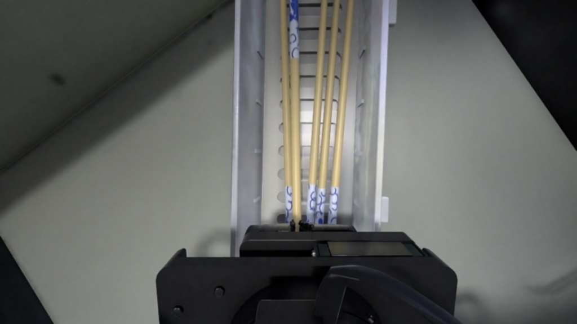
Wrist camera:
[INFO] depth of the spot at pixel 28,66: 6.8 inches.
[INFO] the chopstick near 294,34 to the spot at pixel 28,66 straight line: 7.3 inches.
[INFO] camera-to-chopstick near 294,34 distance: 7.7 inches.
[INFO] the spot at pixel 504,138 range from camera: 8.1 inches.
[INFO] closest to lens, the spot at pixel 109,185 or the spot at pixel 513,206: The spot at pixel 513,206.
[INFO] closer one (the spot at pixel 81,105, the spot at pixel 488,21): The spot at pixel 488,21.
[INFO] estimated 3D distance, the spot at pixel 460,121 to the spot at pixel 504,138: 1.4 inches.
